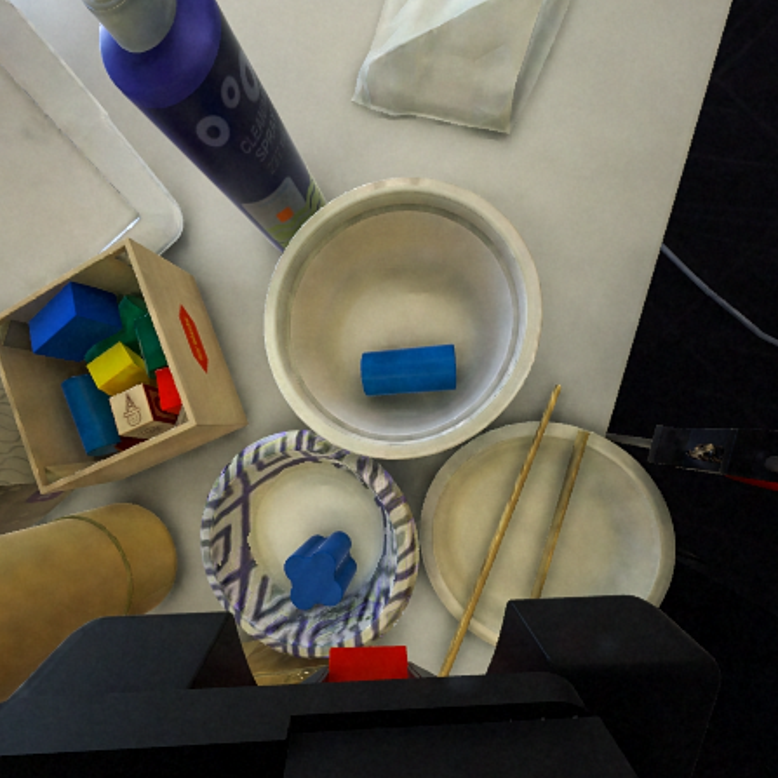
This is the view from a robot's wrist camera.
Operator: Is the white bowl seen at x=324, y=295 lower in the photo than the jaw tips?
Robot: No
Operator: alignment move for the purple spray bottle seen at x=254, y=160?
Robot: 51 millimetres to the left, then 211 millimetres up
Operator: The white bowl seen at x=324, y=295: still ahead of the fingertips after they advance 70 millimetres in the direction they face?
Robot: Yes
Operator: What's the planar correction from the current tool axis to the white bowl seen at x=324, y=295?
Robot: 24 millimetres to the left, then 154 millimetres up
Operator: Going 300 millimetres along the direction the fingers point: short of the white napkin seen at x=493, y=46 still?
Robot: No
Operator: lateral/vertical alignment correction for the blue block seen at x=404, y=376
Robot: 28 millimetres to the right, then 103 millimetres up
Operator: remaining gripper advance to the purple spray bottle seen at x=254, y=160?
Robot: 95 millimetres
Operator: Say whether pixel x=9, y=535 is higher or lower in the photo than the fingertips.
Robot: Higher
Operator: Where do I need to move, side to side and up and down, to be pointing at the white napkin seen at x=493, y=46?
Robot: 83 millimetres to the right, then 298 millimetres up
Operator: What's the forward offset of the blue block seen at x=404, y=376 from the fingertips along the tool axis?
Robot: 111 millimetres
